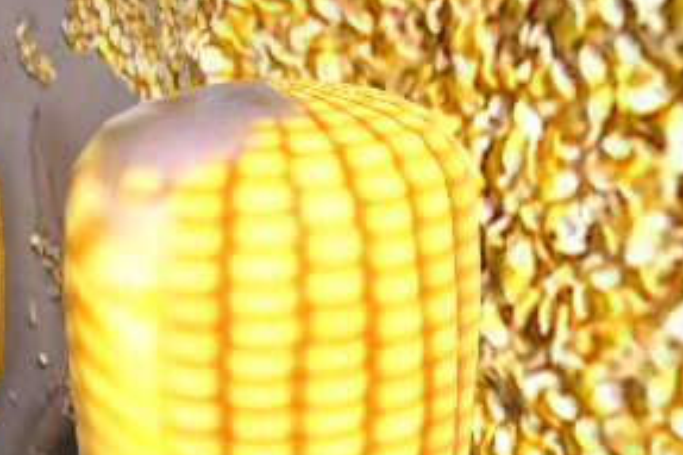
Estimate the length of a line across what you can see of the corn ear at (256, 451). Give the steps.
Real span ≈ 5.4 cm
Endpoints: (79, 451), (468, 451)
Span in the image = 468 - 79 = 389 px
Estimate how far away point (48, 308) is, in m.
0.706
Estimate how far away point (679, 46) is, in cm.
27.3
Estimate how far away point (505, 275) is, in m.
0.328
